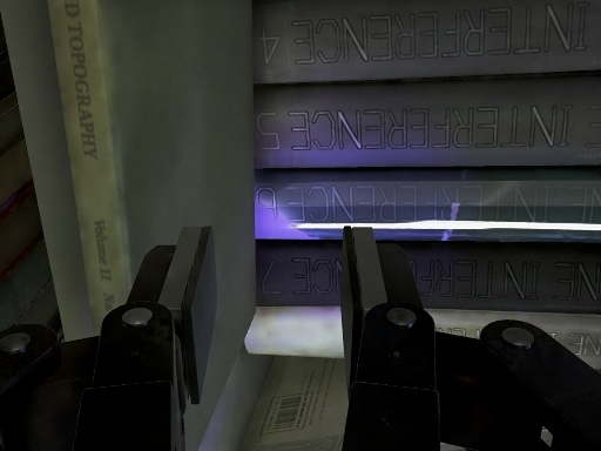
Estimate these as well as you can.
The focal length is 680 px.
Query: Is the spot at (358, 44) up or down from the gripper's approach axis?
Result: up
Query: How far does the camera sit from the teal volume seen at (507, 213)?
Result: 12.9 inches
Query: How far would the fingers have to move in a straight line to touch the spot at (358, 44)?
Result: 6.8 inches
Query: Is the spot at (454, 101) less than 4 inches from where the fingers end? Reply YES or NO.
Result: NO
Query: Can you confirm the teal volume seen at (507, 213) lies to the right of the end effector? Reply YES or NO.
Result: YES
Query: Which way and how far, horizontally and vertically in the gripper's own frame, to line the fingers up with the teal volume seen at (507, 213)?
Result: 4.1 inches to the right, 2.4 inches down
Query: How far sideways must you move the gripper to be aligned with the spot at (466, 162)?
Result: 3.3 inches to the right
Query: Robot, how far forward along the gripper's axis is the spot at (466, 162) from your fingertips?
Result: 6.4 inches
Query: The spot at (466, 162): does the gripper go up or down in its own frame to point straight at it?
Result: down
